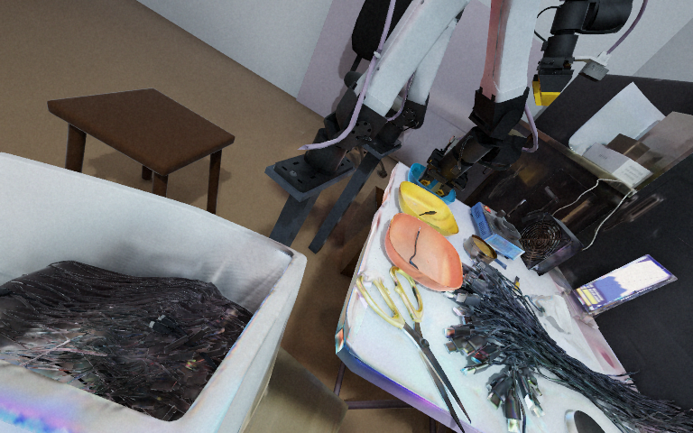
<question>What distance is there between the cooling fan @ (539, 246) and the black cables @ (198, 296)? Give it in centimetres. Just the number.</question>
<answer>75.6</answer>
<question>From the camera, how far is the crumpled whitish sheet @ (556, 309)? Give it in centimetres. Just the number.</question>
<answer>52.4</answer>
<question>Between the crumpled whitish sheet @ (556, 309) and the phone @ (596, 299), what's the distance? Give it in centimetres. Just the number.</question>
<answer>15.5</answer>
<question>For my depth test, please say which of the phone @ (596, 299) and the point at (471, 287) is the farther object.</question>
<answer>phone @ (596, 299)</answer>
